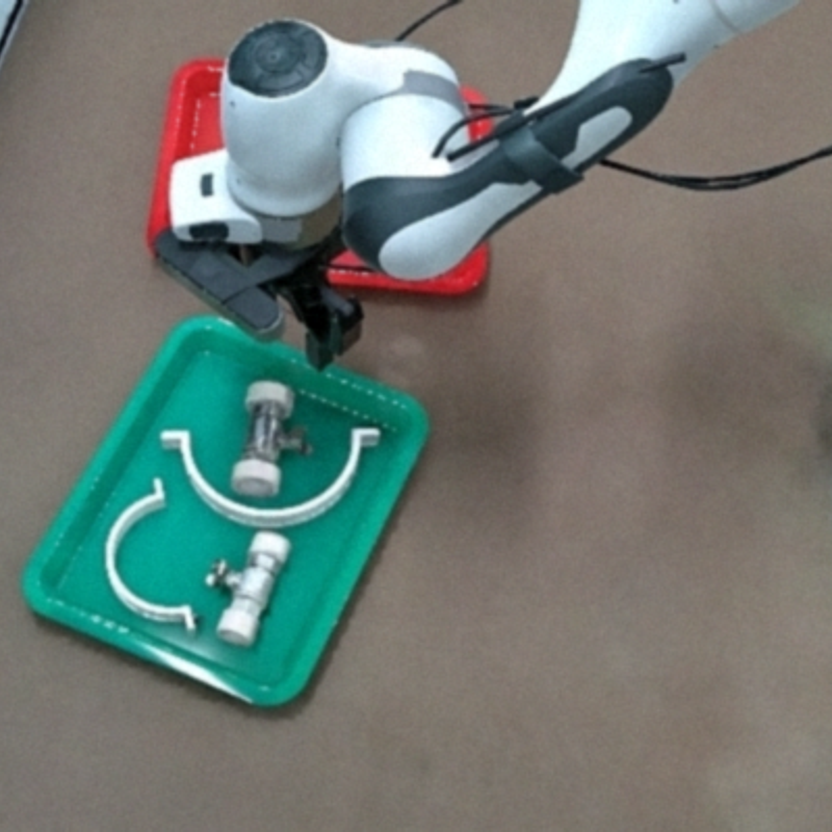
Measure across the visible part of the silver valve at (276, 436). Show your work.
Physical size ≈ 10.8 cm
Edge pixels: (265, 499), (285, 387)
Apparent size = √((285 − 265)² + (499 − 387)²) = 114 px
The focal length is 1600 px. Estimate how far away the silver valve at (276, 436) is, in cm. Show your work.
Distance = focal length × physical size / apparent size = 1600 × 10.8 / 114 = 151.6 cm
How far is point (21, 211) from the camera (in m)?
1.601
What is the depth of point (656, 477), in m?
1.572
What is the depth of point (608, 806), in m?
1.406
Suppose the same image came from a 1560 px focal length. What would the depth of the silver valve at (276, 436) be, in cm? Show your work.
Distance = focal length × physical size / apparent size = 1560 × 10.8 / 114 = 147.8 cm
